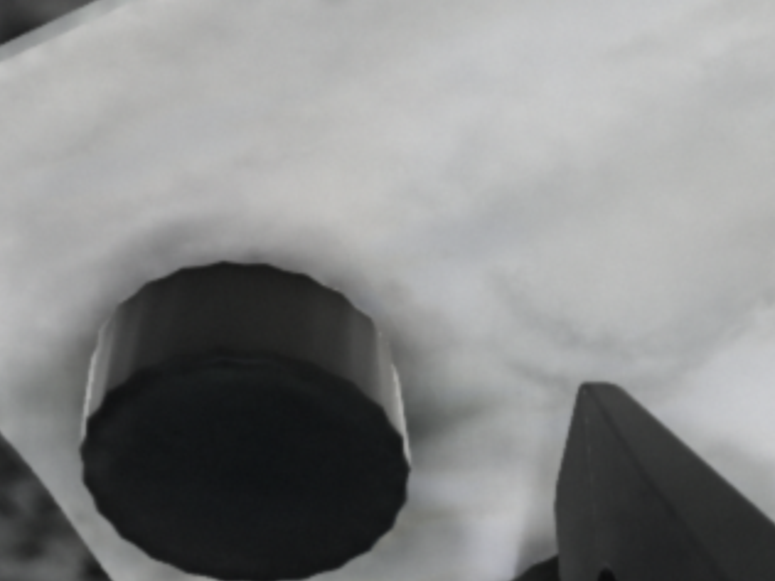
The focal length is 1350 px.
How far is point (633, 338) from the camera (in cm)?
11.6
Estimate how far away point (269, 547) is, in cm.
11.3
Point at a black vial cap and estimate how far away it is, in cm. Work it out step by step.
Location: (269, 444)
Opposite edges: (84, 410), (405, 435)
Apparent size = sqrt((405 - 84)^2 + (435 - 410)^2) = 322 px
Physical size: about 2.5 cm
Depth = focal length * physical size / apparent size = 1350 * 2.5 / 322 = 10.5 cm
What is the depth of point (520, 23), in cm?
10.0
